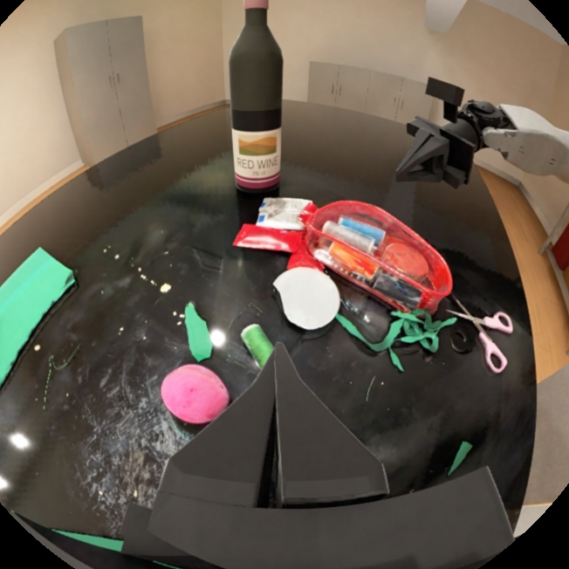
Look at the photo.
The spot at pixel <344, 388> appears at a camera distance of 183 mm.
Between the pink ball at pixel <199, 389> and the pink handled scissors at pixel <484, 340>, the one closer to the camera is the pink ball.
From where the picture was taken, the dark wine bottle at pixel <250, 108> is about 248 mm away.
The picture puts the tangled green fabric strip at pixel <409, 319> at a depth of 218 mm.
